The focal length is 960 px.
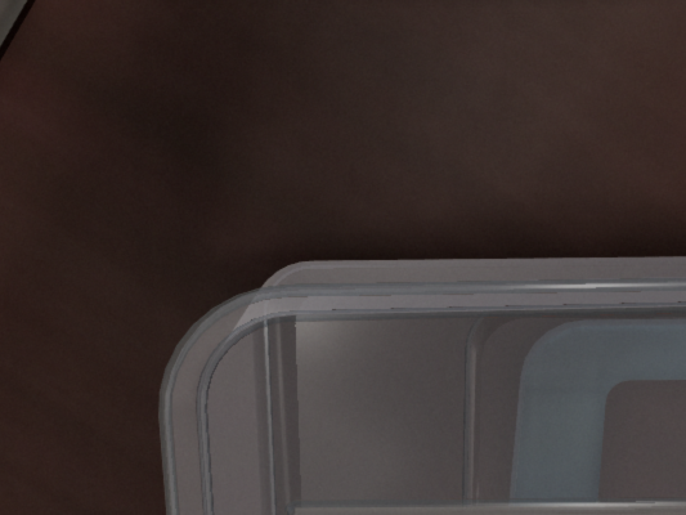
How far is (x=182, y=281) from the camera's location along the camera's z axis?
21.6 cm

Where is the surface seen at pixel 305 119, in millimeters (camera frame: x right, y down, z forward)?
(-8, -30, 206)

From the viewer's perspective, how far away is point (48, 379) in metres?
0.223

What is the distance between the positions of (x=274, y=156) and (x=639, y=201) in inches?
3.13

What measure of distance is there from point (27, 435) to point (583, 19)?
156 mm

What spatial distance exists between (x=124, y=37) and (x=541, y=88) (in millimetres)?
88

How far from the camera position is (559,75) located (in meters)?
0.203

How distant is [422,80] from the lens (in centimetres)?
20.4

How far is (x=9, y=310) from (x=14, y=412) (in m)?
0.025

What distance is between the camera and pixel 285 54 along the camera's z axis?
203 mm

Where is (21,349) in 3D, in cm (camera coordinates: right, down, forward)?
(-7.4, 2.1, 22.1)

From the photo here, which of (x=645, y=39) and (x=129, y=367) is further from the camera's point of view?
(x=129, y=367)

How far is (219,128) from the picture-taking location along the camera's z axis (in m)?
0.207

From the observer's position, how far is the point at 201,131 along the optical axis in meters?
0.207

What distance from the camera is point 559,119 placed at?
0.205m

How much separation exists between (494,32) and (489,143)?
2.3 cm

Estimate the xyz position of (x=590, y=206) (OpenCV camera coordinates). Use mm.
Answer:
(54, -11, 210)

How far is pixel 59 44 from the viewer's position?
20.3 centimetres

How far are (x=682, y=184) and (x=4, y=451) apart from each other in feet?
0.547

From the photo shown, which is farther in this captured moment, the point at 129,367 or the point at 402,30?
the point at 129,367
